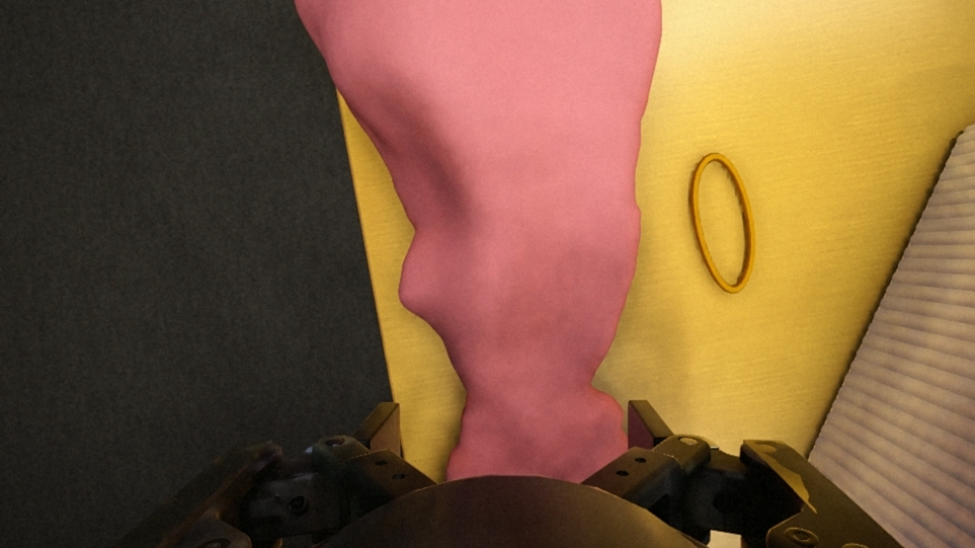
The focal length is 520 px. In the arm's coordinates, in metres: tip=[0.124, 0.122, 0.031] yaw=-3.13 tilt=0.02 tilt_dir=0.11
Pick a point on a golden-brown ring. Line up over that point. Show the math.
Golden-brown ring: pixel (693, 188)
Going straight down, the gripper lands at: (515, 404)
Error right in the picture ~ 0.080 m
Error up in the picture ~ 0.091 m
Picture right, in the arm's axes = (cos(yaw), sin(yaw)) = (cos(-3.13), sin(-3.13)) = (-1.000, -0.012)
Picture up, in the arm's axes = (-sin(yaw), cos(yaw)) = (0.012, -1.000)
Move = error right * picture right + error up * picture up = 0.080 * (-1.000, -0.012) + 0.091 * (0.012, -1.000) = (-0.079, -0.092) m
New position = tip + move = (0.124, 0.122) + (-0.079, -0.092) = (0.045, 0.030) m
Length of the move = sqrt((-0.079)**2 + (-0.092)**2) = 0.121 m
Lined up before the move (within 0.02 m)? 0.121 >= 0.02, so no
